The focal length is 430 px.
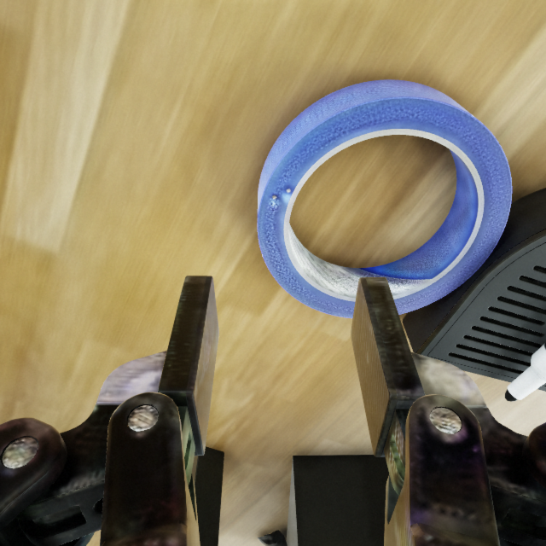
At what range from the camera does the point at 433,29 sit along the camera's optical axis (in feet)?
0.52

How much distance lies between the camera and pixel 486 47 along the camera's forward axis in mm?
162

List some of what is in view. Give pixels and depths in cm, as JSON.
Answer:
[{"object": "blue tape roll", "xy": [472, 220], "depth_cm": 18.1}, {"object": "marker", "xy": [526, 383], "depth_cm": 21.4}, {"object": "drip tray", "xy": [521, 265], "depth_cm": 18.5}]

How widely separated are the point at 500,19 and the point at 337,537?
28.9 cm

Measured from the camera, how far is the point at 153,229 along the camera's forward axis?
206 millimetres

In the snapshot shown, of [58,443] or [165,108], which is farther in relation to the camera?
[165,108]

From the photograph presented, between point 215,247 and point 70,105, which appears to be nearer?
point 70,105

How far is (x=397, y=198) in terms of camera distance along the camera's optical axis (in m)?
0.20

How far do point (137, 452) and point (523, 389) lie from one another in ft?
0.69

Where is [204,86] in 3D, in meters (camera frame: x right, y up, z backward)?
(-0.027, 0.072, -0.168)

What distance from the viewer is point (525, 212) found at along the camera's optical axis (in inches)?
7.44

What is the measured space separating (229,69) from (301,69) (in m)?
0.03

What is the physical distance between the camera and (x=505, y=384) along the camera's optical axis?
28.1cm

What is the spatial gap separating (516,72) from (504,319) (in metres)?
0.11

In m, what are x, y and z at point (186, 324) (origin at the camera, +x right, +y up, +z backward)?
(-0.019, -0.011, -0.096)

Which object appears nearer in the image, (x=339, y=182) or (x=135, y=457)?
(x=135, y=457)

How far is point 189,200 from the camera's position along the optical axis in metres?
0.20

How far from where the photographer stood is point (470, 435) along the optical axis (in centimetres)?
7.2
